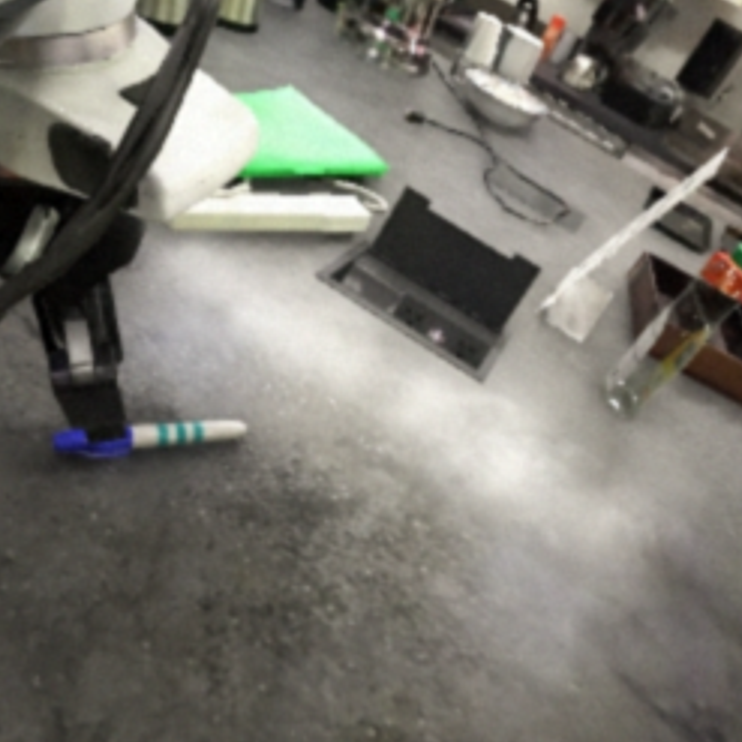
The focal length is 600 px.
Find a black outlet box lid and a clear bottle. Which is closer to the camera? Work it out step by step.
Black outlet box lid: at (449, 250), depth ~ 76.1 cm
Clear bottle: at (647, 367), depth ~ 68.2 cm
Comparison: 68.2 < 76.1
Closer: clear bottle
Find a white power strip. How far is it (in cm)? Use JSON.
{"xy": [325, 208], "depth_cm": 73.4}
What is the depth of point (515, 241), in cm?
97.1
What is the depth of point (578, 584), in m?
0.523
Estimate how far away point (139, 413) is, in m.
0.473
